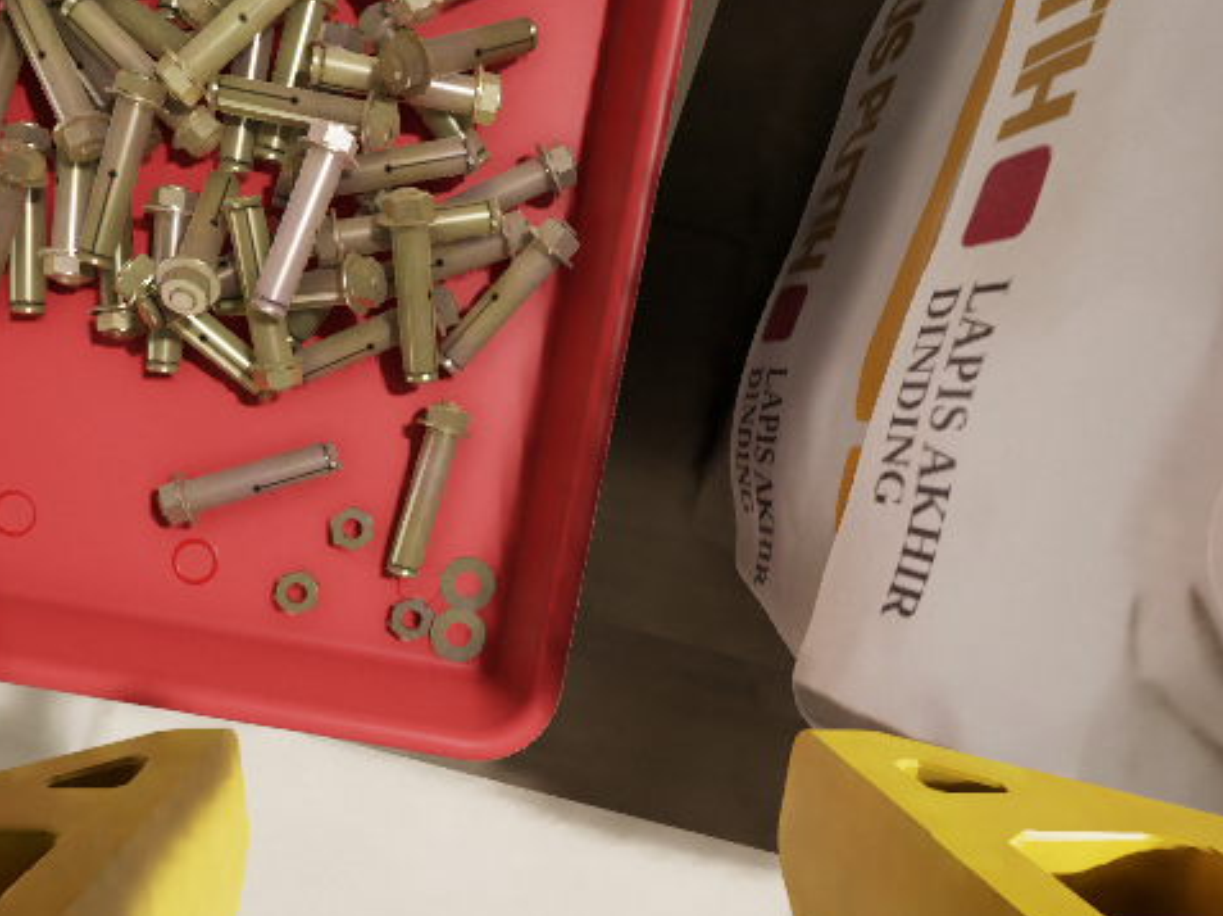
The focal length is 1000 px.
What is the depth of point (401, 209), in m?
0.297
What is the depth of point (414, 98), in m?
0.313
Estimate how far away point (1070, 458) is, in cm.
20.1
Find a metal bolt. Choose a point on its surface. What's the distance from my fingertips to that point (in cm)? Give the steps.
Where the fingertips would meet: pixel (508, 780), depth ~ 8.3 cm
Metal bolt: pixel (203, 496), depth ~ 32.6 cm
Ahead = object depth - fingertip depth = 32.6 - 8.3 = 24.3 cm
Right of the fingertips ~ -8.9 cm
Down from the fingertips ~ -2.4 cm
Total distance = sqrt(ahead**2 + right**2 + down**2) = sqrt(24.3**2 + (-8.9)**2 + (-2.4)**2) = 26.0 cm
